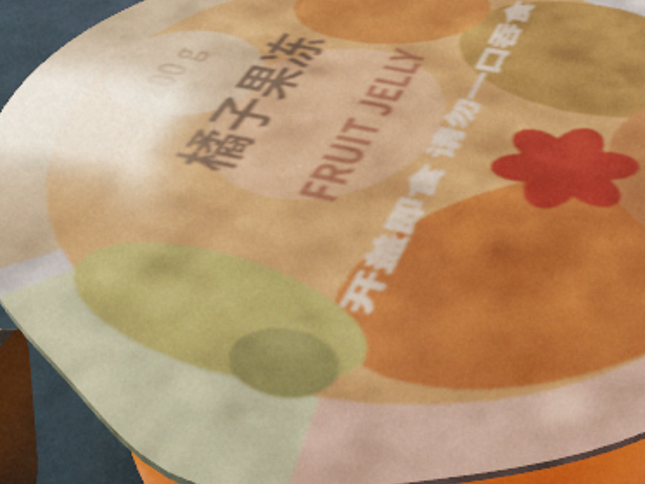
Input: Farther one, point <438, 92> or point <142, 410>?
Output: point <438, 92>
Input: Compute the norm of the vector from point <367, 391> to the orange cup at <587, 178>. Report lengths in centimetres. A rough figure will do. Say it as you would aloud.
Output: four centimetres
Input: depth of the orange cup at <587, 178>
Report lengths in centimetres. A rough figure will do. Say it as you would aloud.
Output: thirteen centimetres
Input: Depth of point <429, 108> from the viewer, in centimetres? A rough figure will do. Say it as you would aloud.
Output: fourteen centimetres
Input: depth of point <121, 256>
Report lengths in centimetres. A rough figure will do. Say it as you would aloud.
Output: thirteen centimetres
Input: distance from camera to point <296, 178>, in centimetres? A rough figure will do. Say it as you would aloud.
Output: thirteen centimetres
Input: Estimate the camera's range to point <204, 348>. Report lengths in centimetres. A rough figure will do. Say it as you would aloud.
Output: twelve centimetres
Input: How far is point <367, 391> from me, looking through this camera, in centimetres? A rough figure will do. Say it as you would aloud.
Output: eleven centimetres
